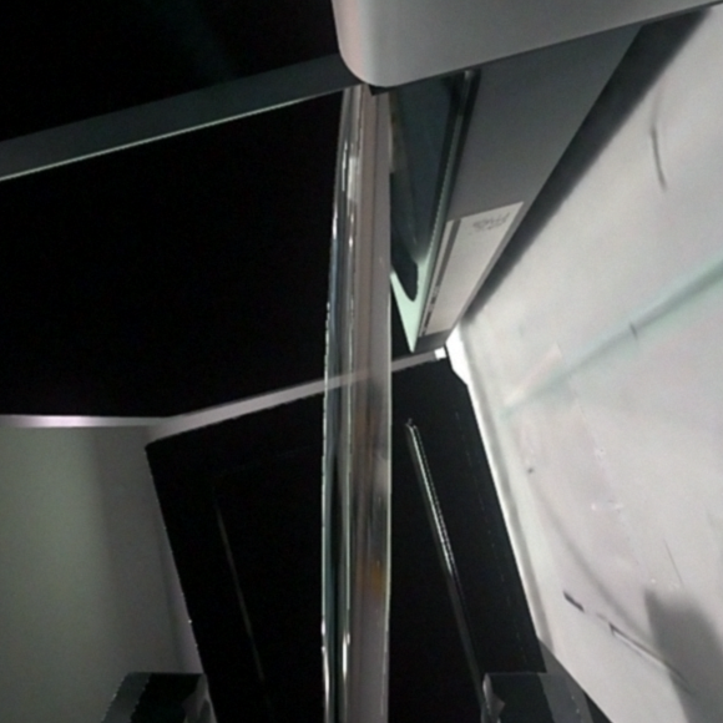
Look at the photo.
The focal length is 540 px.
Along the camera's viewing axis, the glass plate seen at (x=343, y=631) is one hundred one millimetres out.
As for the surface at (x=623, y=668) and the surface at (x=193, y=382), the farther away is the surface at (x=193, y=382).
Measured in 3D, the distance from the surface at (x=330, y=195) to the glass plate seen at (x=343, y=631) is four hundred eighty-two millimetres.
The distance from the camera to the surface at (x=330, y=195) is five hundred thirty-one millimetres.
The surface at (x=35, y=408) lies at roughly three hundred twenty-five millimetres from the camera.
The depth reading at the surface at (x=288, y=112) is five hundred forty-three millimetres.
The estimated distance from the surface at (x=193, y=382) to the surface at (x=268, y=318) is ninety-three millimetres.
